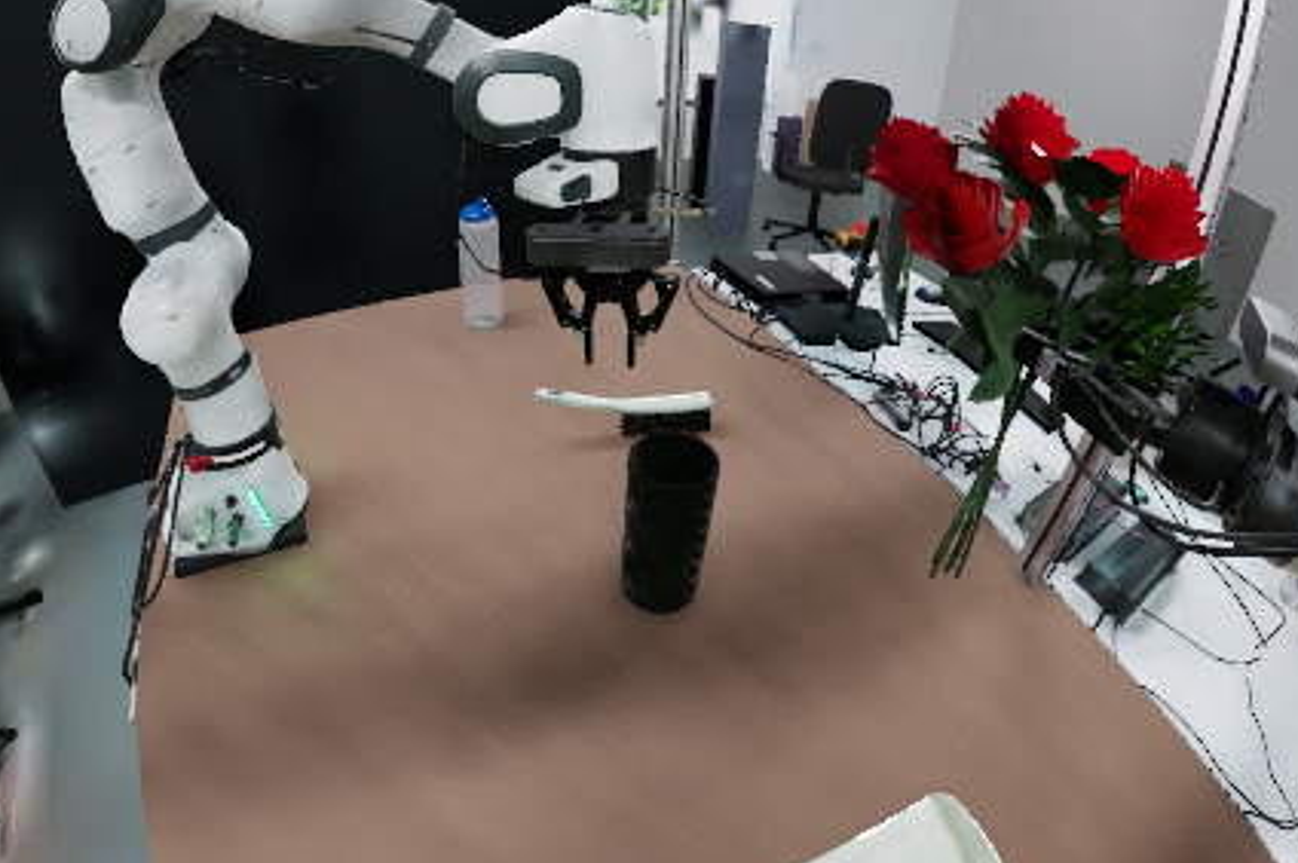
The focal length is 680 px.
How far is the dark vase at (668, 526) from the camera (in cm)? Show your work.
Real size ≈ 21.1 cm
Edge pixels: (661, 614), (676, 431)
Apparent size = √((676 − 661)² + (614 − 431)²) = 184 px
Depth = focal length × real size / apparent size = 680 × 21.1 / 184 = 78.0 cm
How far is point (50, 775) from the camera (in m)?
1.243
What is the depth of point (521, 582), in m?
0.828
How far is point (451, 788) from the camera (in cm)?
62.7
